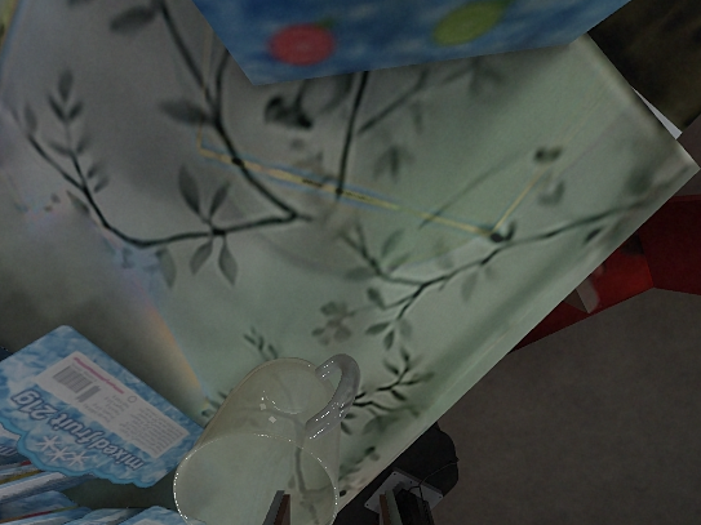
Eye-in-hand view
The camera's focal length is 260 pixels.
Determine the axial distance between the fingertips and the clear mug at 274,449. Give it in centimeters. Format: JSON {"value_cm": 7.9}
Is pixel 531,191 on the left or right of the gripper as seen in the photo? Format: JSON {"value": "right"}
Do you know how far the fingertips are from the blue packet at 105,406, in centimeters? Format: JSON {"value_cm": 18.9}
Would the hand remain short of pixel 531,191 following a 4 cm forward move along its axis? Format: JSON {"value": true}
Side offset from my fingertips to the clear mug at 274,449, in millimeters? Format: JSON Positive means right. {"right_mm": -52}
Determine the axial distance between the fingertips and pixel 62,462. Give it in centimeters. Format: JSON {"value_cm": 6.5}
